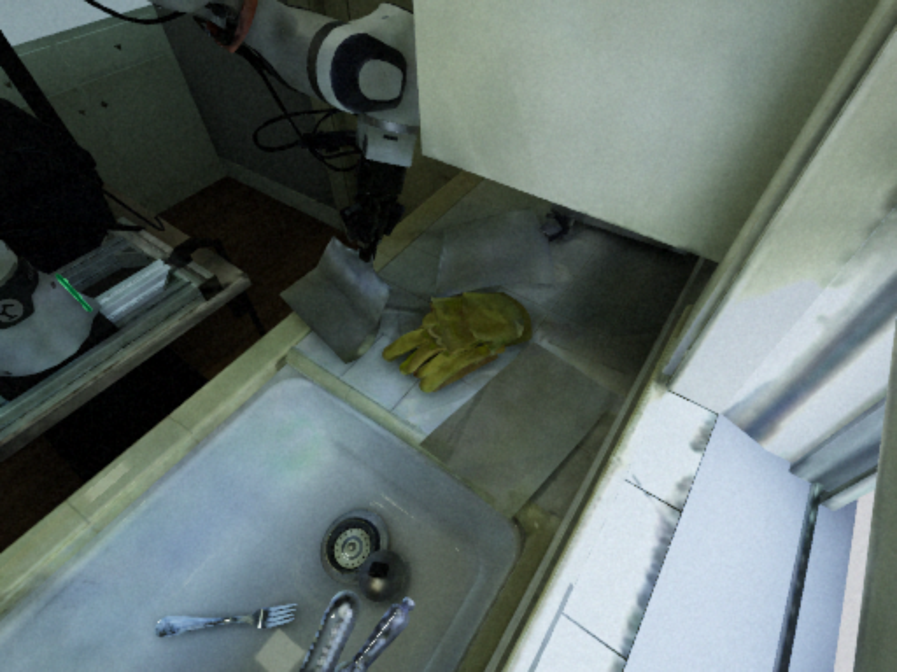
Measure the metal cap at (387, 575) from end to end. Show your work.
Actual size ≈ 7.3 cm
Opposite edges: (359, 575), (406, 575)
Apparent size = 406 − 359 = 47 px
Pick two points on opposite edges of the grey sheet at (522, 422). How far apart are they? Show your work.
Actual size ≈ 16.4 cm
Opposite edges: (482, 387), (563, 459)
Apparent size = √((563 − 482)² + (459 − 387)²) = 108 px
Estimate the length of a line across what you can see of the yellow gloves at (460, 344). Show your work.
Actual size ≈ 14.4 cm
Opposite edges: (435, 297), (474, 370)
Apparent size = √((474 − 435)² + (370 − 297)²) = 83 px
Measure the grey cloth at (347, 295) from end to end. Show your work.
Actual size ≈ 14.9 cm
Opposite edges: (313, 330), (374, 269)
Apparent size = √((374 − 313)² + (330 − 269)²) = 86 px
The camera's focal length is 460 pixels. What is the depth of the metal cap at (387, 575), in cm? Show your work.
Distance from the camera = focal length × actual size ÷ apparent size = 460 × 7.3 ÷ 47 = 71.4 cm
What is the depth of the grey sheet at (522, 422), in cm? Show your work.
Distance from the camera = focal length × actual size ÷ apparent size = 460 × 16.4 ÷ 108 = 69.9 cm
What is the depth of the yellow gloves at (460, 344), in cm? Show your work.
Distance from the camera = focal length × actual size ÷ apparent size = 460 × 14.4 ÷ 83 = 79.8 cm
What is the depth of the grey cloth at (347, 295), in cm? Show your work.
Distance from the camera = focal length × actual size ÷ apparent size = 460 × 14.9 ÷ 86 = 79.7 cm
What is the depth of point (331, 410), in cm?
77.4
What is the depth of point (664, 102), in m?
0.345
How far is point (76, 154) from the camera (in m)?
0.819
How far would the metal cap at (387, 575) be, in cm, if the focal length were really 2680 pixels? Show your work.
Distance from the camera = focal length × actual size ÷ apparent size = 2680 × 7.3 ÷ 47 = 416.3 cm
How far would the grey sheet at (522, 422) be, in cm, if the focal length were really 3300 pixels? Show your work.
Distance from the camera = focal length × actual size ÷ apparent size = 3300 × 16.4 ÷ 108 = 501.1 cm
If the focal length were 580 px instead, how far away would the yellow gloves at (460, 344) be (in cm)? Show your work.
Distance from the camera = focal length × actual size ÷ apparent size = 580 × 14.4 ÷ 83 = 100.6 cm
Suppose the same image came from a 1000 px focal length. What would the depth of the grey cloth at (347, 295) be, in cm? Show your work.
Distance from the camera = focal length × actual size ÷ apparent size = 1000 × 14.9 ÷ 86 = 173.3 cm
